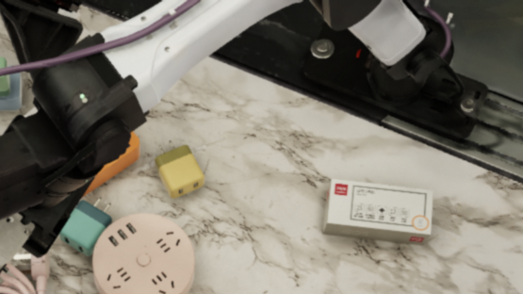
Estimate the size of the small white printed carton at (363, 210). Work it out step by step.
Actual size: about 11.5 cm
Edge pixels: (325, 206), (431, 217)
Size in pixels = sqrt((431 - 325)^2 + (217 - 206)^2) = 107 px
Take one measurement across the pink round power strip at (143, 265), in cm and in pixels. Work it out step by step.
Actual size: about 10.8 cm
Edge pixels: (92, 265), (195, 265)
Size in pixels = 195 - 92 = 103 px
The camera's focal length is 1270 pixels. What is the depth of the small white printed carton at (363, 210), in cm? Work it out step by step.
Distance = focal length * actual size / size in pixels = 1270 * 11.5 / 107 = 136.5 cm
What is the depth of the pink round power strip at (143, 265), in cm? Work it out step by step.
Distance = focal length * actual size / size in pixels = 1270 * 10.8 / 103 = 133.2 cm
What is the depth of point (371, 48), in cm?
127.0
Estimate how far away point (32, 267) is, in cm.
133.6
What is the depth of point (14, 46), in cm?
130.9
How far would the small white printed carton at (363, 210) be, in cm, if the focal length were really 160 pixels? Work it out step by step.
Distance = focal length * actual size / size in pixels = 160 * 11.5 / 107 = 17.2 cm
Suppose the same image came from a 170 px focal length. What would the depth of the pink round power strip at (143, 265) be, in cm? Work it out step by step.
Distance = focal length * actual size / size in pixels = 170 * 10.8 / 103 = 17.8 cm
